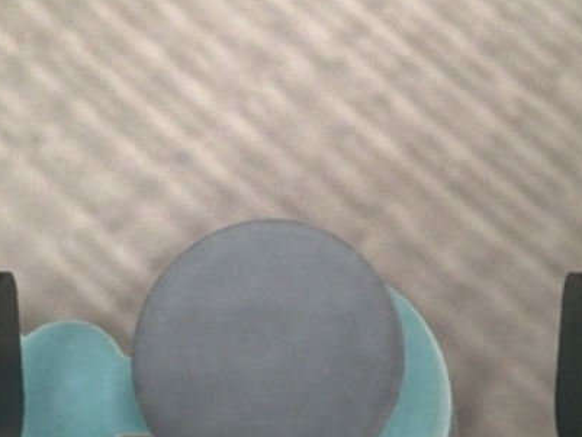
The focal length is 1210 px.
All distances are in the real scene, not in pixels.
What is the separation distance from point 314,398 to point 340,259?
0.02 m

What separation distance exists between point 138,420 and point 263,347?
0.137ft

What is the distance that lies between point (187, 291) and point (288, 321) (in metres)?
0.01

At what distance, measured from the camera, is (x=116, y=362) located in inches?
7.16

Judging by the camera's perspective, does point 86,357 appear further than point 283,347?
Yes

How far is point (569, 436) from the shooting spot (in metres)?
0.14

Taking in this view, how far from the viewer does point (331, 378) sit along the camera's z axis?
141 mm

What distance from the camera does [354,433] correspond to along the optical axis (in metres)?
0.14

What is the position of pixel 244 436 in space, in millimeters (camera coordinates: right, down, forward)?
(-5, 25, 141)

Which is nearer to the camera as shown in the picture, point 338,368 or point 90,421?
point 338,368

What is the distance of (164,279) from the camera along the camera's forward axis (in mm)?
151

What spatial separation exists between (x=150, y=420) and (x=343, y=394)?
0.02 m

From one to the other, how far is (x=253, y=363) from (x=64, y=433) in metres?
0.04

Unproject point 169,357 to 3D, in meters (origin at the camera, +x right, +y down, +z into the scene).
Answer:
(-0.015, 0.017, 0.147)

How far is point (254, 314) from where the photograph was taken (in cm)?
14.5

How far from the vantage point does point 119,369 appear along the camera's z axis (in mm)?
180

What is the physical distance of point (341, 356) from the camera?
0.464 ft

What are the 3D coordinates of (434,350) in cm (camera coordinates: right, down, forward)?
(2.0, 1.8, 16.8)

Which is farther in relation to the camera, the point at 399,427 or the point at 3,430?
the point at 399,427

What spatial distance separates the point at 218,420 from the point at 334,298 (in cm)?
2.0

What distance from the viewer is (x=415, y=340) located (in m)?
0.17
